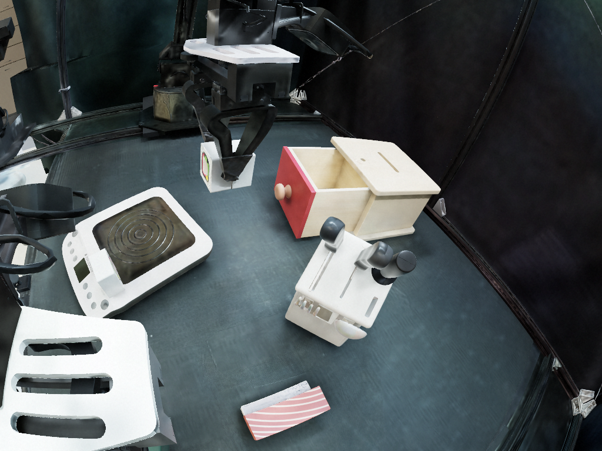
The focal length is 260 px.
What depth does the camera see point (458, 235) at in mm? 474 millimetres
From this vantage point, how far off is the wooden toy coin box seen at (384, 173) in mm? 377 millimetres
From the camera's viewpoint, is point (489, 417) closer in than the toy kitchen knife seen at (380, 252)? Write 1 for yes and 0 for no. 0
